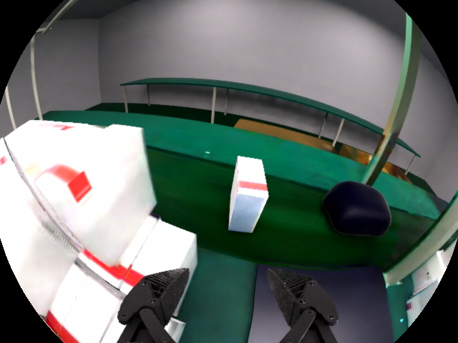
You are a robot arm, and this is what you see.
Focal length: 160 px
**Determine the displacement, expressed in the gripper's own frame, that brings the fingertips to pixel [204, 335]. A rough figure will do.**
4 cm to the left, 18 cm down and 4 cm forward.

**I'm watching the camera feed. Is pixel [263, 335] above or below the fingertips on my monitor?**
Below.

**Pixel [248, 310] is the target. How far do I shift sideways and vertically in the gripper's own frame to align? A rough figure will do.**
4 cm to the right and 15 cm down.

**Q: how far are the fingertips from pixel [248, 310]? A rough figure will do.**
Approximately 18 cm.

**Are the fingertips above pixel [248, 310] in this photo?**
Yes.

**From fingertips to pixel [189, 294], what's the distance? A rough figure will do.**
Approximately 17 cm.

